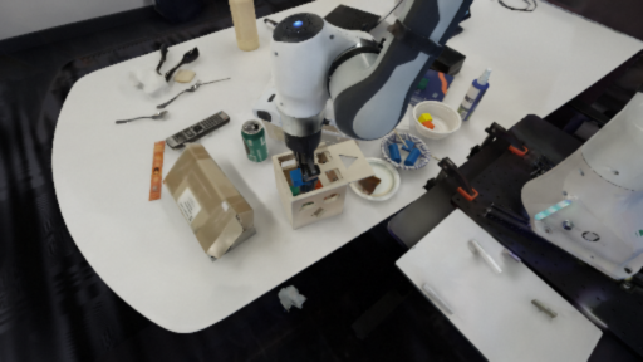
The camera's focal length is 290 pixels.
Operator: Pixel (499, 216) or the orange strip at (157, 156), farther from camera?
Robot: The orange strip at (157, 156).
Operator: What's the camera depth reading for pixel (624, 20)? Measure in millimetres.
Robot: 1391 mm.
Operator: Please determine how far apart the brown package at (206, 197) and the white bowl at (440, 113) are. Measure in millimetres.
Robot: 788 mm.
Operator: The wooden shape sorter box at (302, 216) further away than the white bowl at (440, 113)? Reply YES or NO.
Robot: NO.
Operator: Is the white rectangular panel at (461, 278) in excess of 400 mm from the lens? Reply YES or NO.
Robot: YES.
